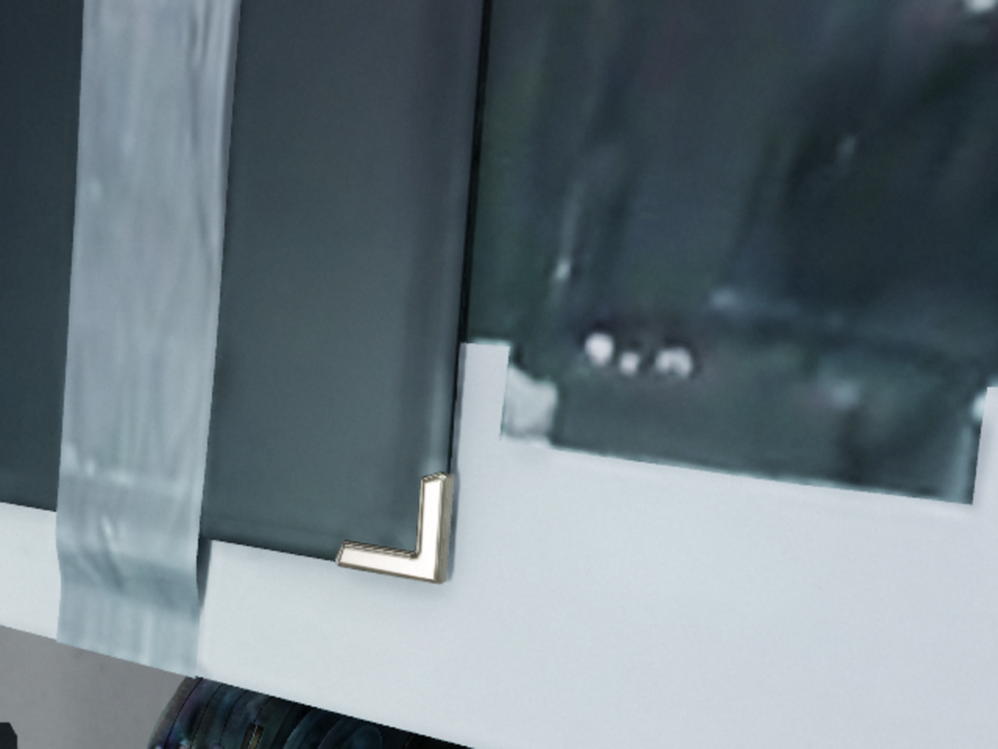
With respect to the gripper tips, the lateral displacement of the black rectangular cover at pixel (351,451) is 1.2 in to the left.
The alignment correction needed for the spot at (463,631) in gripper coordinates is 0.1 in to the left and 1.7 in down.
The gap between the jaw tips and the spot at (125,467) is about 8.4 in.
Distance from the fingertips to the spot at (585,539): 5.9 in.
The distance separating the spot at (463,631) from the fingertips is 6.4 in.
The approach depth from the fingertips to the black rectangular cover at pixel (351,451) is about 6.5 in.
